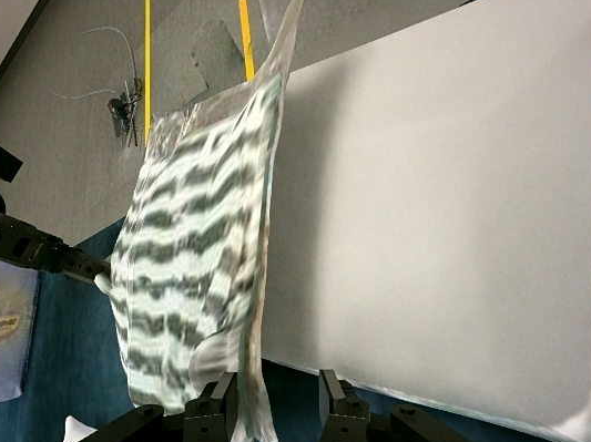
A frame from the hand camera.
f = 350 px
ok so the spot at pixel (89,363) and the spot at pixel (221,347), which one is further away from the camera in this shot
Answer in a sentence.

The spot at pixel (89,363) lies farther out.

Can you tell if the spot at pixel (556,347) is closer to the camera than the spot at pixel (217,136)? (yes/no)

Yes.

Tell me: the spot at pixel (87,379) or the spot at pixel (388,51), which is nearer the camera? Answer in a sentence.

That would be the spot at pixel (388,51).

How far apart, point to point, are the spot at pixel (87,379) and the spot at pixel (388,51)? Tell me briefly.

Roughly 43.7 cm.

Tell me how far into the scene the spot at pixel (359,94) sits, measured from the camera. Tell me briefly.

Somewhere near 20.8 cm.

